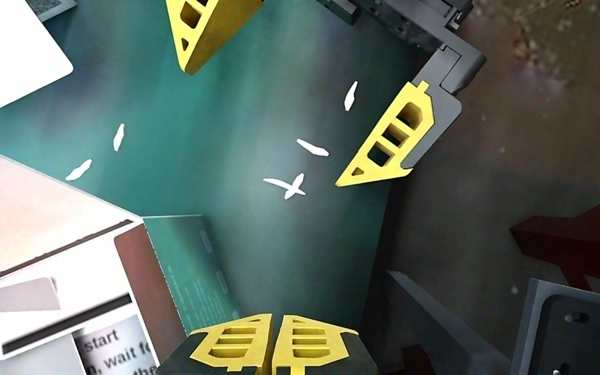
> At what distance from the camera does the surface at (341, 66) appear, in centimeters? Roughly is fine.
30 centimeters.
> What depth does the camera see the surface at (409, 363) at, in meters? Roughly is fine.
0.92 meters.
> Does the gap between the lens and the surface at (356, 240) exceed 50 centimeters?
No.
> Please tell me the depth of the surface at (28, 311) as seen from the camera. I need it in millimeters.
198 millimeters.
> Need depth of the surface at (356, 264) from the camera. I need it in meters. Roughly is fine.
0.29 meters.
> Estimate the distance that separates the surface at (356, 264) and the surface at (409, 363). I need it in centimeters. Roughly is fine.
73 centimeters.
